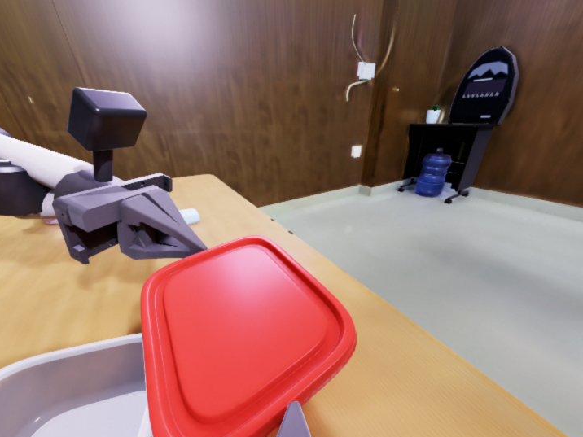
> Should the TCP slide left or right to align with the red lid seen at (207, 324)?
left
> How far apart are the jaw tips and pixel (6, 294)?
42 cm
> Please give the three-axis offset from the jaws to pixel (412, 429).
right: 8 cm, then down: 6 cm, then forward: 4 cm
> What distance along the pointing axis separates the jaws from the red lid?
4 cm
